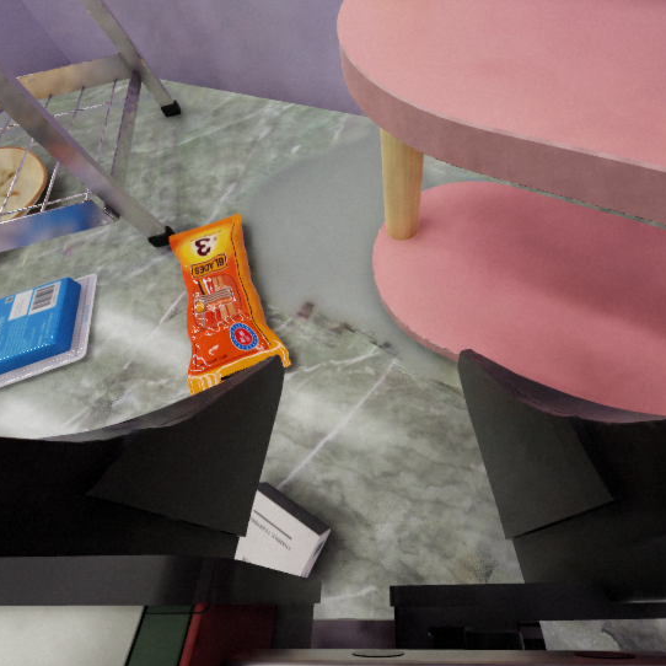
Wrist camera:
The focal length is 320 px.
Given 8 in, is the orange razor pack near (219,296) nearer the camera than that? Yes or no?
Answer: no
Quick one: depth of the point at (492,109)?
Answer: approx. 3.3 in
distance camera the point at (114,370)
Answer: approx. 12.1 in
